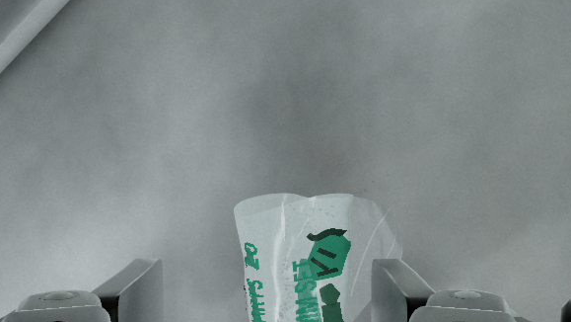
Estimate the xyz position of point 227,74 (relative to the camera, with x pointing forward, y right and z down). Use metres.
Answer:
(0.157, -0.015, -0.022)

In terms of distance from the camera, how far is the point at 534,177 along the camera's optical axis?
0.155 metres

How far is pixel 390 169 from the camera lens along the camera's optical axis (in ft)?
0.513

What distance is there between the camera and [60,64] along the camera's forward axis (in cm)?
15.9

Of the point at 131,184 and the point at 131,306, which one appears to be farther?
the point at 131,184

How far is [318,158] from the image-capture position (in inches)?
6.18

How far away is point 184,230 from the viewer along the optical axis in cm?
15.9

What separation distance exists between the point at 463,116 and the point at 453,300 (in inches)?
2.96

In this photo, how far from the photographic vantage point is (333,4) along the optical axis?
0.155m

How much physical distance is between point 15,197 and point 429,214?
10.8cm

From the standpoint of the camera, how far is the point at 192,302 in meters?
0.160

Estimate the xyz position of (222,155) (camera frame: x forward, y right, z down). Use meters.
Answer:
(0.158, -0.016, -0.001)

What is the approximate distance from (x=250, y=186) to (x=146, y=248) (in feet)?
0.105

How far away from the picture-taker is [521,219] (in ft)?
0.510

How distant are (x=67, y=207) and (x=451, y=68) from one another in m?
0.105

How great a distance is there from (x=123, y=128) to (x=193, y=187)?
0.93 inches

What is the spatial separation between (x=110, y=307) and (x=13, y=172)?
0.078m

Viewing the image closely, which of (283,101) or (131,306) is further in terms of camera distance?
(283,101)

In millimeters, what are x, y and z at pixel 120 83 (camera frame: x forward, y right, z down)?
(158, -42, -20)

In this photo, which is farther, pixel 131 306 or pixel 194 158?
pixel 194 158

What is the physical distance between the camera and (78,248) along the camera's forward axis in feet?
0.527
